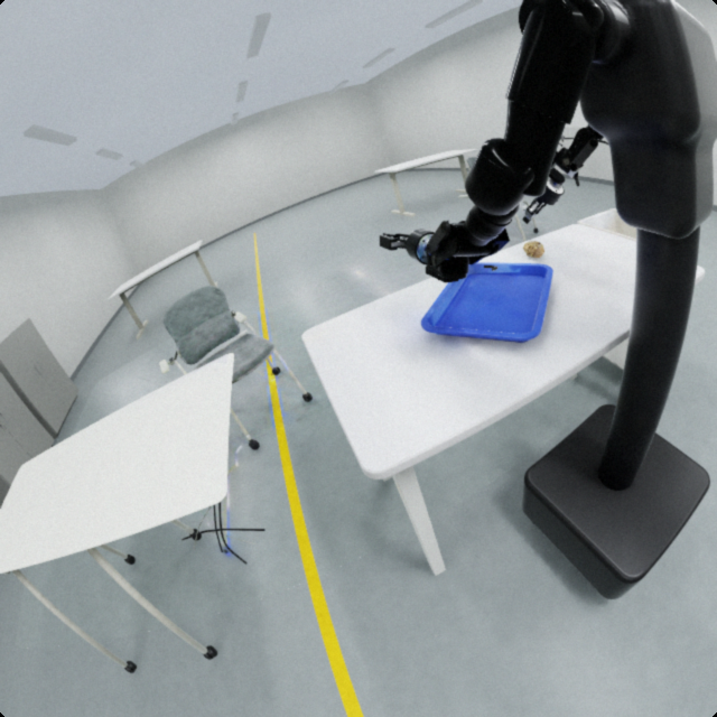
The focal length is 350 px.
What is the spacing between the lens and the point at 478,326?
0.789 m

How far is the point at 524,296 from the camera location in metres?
0.833

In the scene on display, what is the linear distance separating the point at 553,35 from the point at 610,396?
156.3 centimetres

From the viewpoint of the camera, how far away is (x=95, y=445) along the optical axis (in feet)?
2.932

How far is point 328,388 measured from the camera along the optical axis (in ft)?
2.559

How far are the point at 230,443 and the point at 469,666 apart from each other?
1660 mm

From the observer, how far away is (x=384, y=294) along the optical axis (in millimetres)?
2833

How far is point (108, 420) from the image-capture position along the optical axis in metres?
0.998

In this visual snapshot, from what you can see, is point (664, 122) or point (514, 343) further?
point (514, 343)

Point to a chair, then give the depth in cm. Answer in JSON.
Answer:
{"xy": [187, 326], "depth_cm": 201.5}

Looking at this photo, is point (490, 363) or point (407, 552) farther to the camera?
point (407, 552)

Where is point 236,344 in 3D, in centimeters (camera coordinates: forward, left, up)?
(200.2, 73.2, 8.4)

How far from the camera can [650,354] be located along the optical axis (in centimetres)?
51.9

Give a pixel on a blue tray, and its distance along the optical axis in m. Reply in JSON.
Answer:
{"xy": [484, 298], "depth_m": 0.882}

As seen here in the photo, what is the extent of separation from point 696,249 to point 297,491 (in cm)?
161.4

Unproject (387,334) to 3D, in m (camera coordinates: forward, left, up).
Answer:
(0.888, -0.073, 0.062)

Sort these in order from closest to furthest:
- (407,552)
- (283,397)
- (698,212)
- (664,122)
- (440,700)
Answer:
(664,122), (698,212), (440,700), (407,552), (283,397)

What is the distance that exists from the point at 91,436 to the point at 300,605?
96.8 cm

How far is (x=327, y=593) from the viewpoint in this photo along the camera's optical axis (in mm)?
1055
